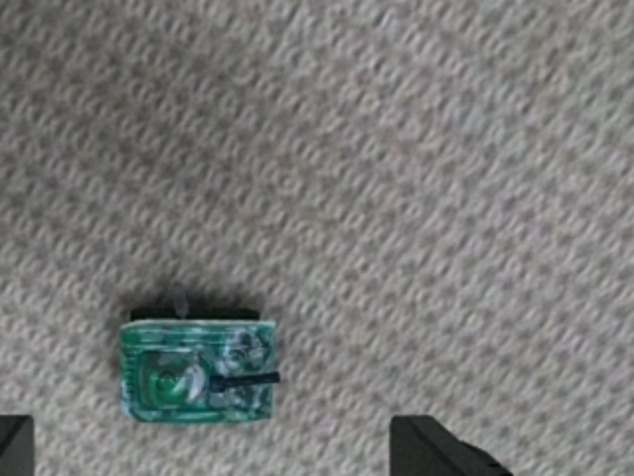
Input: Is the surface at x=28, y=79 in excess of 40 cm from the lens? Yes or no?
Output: no
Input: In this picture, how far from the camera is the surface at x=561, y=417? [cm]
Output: About 26.1 cm from the camera.
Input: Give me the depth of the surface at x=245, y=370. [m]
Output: Around 0.210 m.
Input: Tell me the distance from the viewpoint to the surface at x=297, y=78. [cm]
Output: I'd estimate 20.5 cm.
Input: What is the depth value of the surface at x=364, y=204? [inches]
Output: The camera is 8.7 in from the surface at x=364, y=204.
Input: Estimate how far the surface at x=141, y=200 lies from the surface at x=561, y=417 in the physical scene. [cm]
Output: It's about 16.9 cm.
